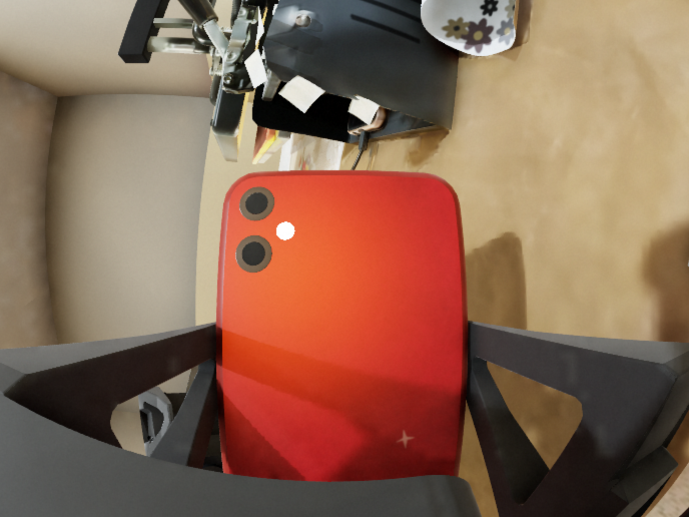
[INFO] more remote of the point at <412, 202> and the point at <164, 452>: The point at <412, 202>.
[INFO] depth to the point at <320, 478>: 77mm.
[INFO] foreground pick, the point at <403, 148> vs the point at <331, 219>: The point at <331, 219>.
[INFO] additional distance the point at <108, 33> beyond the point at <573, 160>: 680mm.
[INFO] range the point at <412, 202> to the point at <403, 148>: 170mm.
